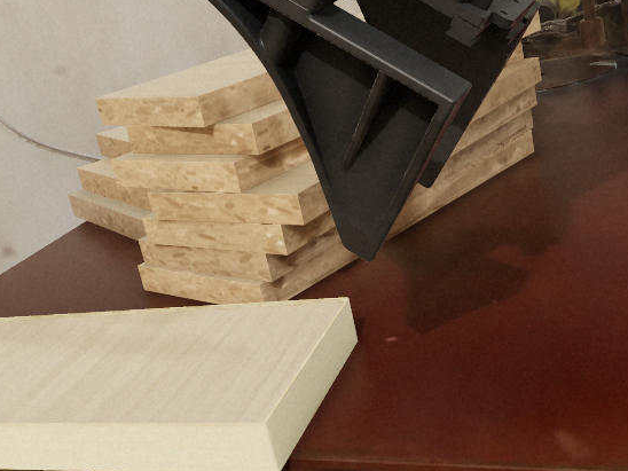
What depth does the camera see point (x=468, y=448) at? (Unit: cm)
33.5cm
Along the viewing direction, how far away is the plank located at (x=199, y=179)? (Unit: cm)
48.8cm
Out of point (x=282, y=434) and point (x=206, y=95), which is closer in?
point (x=282, y=434)
Please compute the straight-line distance between point (x=174, y=428) and the plank located at (x=199, y=179). (Unit: cm)
17.3cm
Distance from point (x=282, y=434) to point (x=343, y=212)? (Unit: cm)
8.8cm
